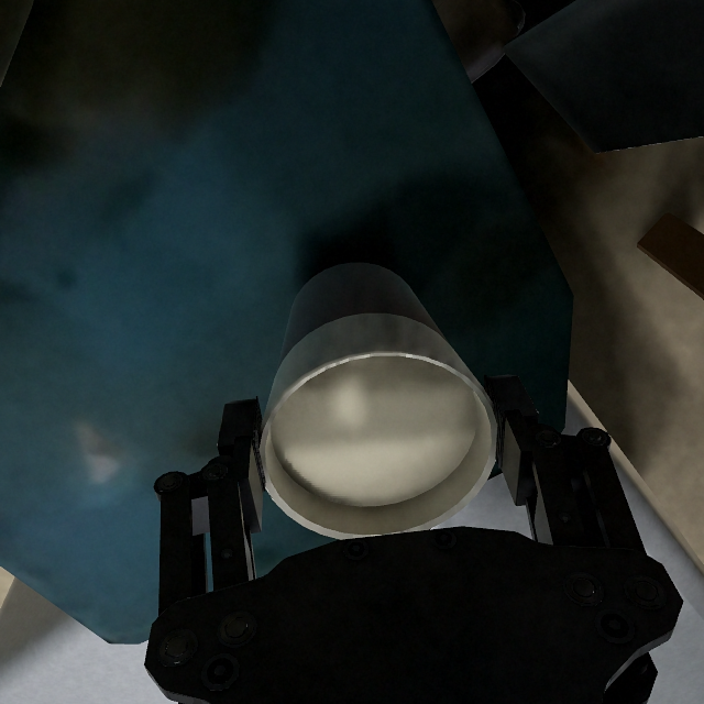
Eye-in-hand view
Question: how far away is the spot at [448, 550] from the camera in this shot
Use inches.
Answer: Approximately 4.7 in.

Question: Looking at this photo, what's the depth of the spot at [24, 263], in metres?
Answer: Approximately 0.224 m.

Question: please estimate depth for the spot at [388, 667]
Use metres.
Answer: Approximately 0.102 m.

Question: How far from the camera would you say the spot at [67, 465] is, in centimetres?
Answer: Approximately 26.9 cm.

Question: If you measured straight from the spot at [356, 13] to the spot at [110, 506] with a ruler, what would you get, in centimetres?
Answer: Approximately 21.8 cm.

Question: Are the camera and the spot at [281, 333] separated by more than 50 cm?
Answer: No.

